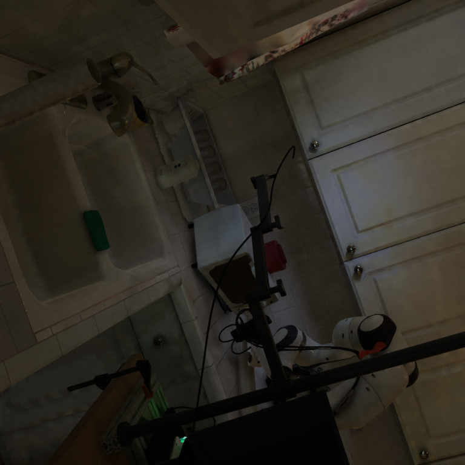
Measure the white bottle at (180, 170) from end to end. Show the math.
True size ~ 15.2 cm
Opposite edges: (156, 180), (199, 163)
Apparent size = sqrt((199 - 156)**2 + (180 - 163)**2) = 46 px
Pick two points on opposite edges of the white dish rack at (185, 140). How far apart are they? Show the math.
True size ~ 39.3 cm
Opposite edges: (176, 104), (212, 206)
Apparent size = sqrt((212 - 176)**2 + (206 - 104)**2) = 108 px
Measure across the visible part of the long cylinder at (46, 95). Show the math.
True size ~ 4.5 cm
Opposite edges: (39, 78), (52, 106)
Apparent size = sqrt((52 - 39)**2 + (106 - 78)**2) = 31 px
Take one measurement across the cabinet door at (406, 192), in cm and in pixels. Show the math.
True size ~ 37.6 cm
Opposite edges: (386, 132), (422, 236)
Apparent size = sqrt((422 - 386)**2 + (236 - 132)**2) = 110 px
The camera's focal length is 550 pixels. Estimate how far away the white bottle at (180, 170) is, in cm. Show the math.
Depth = focal length * true size / apparent size = 550 * 15.2 / 46 = 181.7 cm
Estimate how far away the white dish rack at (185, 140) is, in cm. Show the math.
Depth = focal length * true size / apparent size = 550 * 39.3 / 108 = 200.1 cm
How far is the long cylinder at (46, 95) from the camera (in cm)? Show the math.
Depth = focal length * true size / apparent size = 550 * 4.5 / 31 = 79.8 cm
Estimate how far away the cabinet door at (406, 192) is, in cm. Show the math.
Depth = focal length * true size / apparent size = 550 * 37.6 / 110 = 188.0 cm
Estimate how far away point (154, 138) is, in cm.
196.5
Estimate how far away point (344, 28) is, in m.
1.88
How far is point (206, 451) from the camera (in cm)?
102.4
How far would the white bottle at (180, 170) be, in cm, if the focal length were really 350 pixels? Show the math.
Depth = focal length * true size / apparent size = 350 * 15.2 / 46 = 115.7 cm
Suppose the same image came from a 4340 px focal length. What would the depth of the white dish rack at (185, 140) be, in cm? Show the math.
Depth = focal length * true size / apparent size = 4340 * 39.3 / 108 = 1579.3 cm
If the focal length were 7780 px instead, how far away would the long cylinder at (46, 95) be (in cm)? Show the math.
Depth = focal length * true size / apparent size = 7780 * 4.5 / 31 = 1129.4 cm
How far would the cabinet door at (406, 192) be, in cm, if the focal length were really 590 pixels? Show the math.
Depth = focal length * true size / apparent size = 590 * 37.6 / 110 = 201.7 cm
